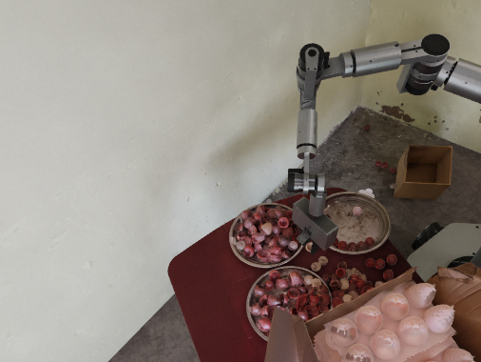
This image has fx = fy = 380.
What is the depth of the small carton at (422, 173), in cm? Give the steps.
Physical size ~ 31.7 cm
Edges: (421, 199), (424, 145)
Size in the image = sqrt((424 - 421)**2 + (199 - 145)**2) = 54 px
Depth = focal length * physical size / size in the image = 380 * 31.7 / 54 = 223.1 cm
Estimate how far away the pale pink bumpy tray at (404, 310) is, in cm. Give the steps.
Physical size ~ 16.7 cm
Edges: (378, 294), (410, 357)
Size in the image = sqrt((410 - 378)**2 + (357 - 294)**2) = 71 px
Depth = focal length * physical size / size in the image = 380 * 16.7 / 71 = 89.4 cm
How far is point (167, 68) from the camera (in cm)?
131.5
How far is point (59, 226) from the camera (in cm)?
128.6
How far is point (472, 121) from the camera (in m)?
2.267
